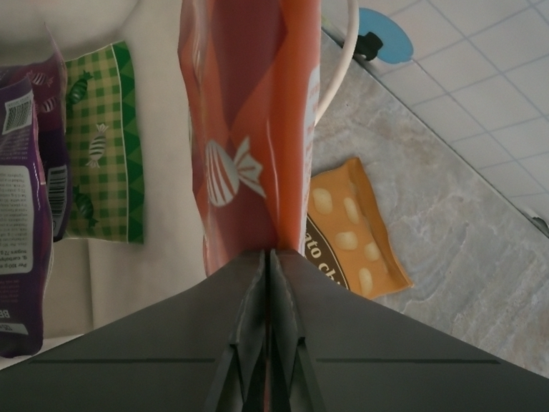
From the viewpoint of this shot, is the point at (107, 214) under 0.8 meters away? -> yes
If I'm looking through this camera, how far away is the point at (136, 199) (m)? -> 0.404 meters
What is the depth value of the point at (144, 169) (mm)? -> 405 millimeters
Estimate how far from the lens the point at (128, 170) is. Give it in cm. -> 40.8 centimeters
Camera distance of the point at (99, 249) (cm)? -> 48.4 centimeters
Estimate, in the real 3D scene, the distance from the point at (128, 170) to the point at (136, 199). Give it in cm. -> 2.0 centimeters
